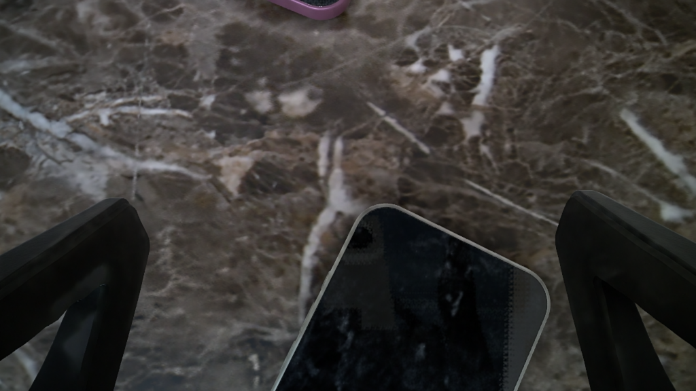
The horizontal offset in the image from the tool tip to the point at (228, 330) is 4 centimetres left.
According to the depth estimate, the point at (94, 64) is 17 centimetres from the camera.
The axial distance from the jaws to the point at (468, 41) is 10 centimetres.
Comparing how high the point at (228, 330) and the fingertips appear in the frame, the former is lower.
